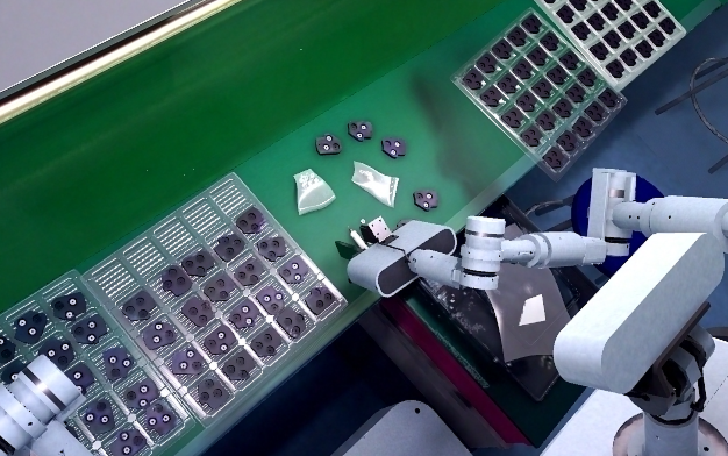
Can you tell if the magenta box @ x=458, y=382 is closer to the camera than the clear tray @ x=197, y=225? no
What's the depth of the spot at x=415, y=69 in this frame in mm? 1383 millimeters
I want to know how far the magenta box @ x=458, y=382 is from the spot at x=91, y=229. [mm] 811 millimeters
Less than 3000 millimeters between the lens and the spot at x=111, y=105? yes
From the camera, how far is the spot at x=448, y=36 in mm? 1438 millimeters
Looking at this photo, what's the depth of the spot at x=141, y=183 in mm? 1138 millimeters
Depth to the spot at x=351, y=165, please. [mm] 1263 millimeters
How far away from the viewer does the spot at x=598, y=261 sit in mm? 1079 millimeters
